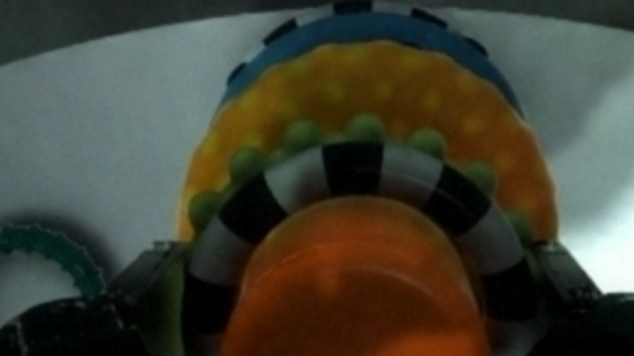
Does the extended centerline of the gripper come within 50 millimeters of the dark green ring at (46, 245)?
No

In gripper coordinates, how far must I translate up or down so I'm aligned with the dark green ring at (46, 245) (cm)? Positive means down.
2.8

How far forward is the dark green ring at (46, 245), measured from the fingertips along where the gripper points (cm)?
13.3

